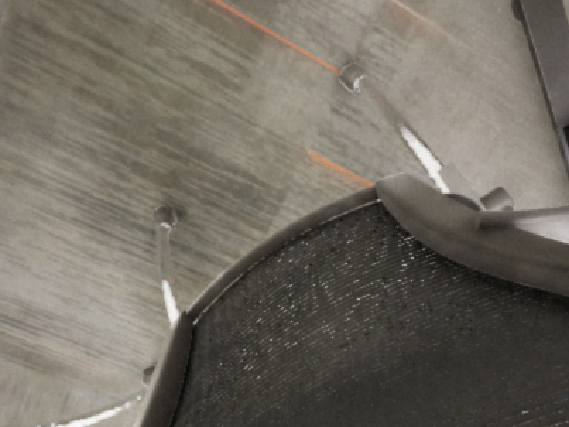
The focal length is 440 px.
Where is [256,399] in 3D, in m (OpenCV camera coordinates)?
(-0.022, 0.144, 0.331)

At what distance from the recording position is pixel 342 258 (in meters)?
0.446

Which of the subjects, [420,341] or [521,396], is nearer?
[521,396]

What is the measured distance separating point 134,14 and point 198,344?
2.200 feet

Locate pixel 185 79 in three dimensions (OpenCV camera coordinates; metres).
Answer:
(-0.196, -0.262, 0.916)

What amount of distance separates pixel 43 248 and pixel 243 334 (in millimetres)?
753

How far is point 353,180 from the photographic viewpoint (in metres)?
0.979

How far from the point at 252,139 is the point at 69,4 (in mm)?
412

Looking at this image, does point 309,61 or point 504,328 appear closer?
point 504,328

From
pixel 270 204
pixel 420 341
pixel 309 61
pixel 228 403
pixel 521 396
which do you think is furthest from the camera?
pixel 270 204

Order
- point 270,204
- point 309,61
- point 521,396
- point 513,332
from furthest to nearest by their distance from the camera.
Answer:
point 270,204
point 309,61
point 513,332
point 521,396

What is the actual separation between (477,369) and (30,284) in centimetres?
107.1

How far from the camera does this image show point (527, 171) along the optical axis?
0.984 metres

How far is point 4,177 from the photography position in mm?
958

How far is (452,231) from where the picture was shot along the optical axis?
1.151ft

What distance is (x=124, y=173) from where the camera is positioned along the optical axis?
0.962 m

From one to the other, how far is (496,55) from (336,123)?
1.122ft

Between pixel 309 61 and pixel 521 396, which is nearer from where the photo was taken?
pixel 521 396

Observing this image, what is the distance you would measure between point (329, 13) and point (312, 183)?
12.91 inches

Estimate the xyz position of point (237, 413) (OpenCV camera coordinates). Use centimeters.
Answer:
(-3.6, 15.6, 33.3)

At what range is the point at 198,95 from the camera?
0.925 metres

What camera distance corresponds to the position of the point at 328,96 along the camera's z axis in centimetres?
93.2

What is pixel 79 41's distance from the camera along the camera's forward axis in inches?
35.19
